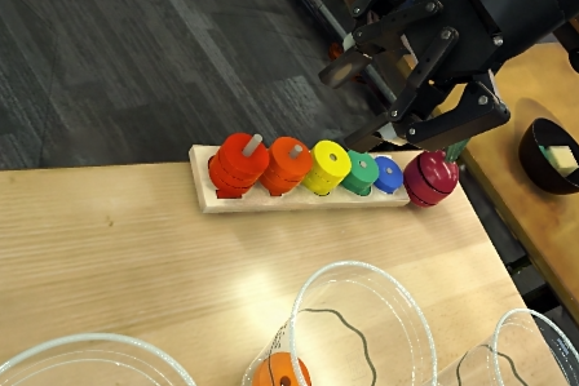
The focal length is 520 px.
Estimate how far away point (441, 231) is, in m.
0.533
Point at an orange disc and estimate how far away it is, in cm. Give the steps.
Position in the image: (278, 147)
Edge pixels: (274, 143), (306, 175)
Apparent size = √((306 − 274)² + (175 − 143)²) = 45 px
Physical size ≈ 3.6 cm
Distance = focal length × physical size ÷ apparent size = 520 × 3.6 ÷ 45 = 41.6 cm
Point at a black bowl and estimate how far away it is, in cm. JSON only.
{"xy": [543, 180], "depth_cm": 98.9}
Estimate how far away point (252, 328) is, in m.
0.358
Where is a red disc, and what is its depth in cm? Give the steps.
Position in the image: (261, 156)
Edge pixels: (223, 142), (263, 171)
Apparent size = √((263 − 223)² + (171 − 142)²) = 49 px
Physical size ≈ 3.6 cm
Distance = focal length × physical size ÷ apparent size = 520 × 3.6 ÷ 49 = 38.2 cm
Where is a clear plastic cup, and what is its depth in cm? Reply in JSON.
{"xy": [520, 378], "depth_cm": 39.0}
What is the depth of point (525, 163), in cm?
101.1
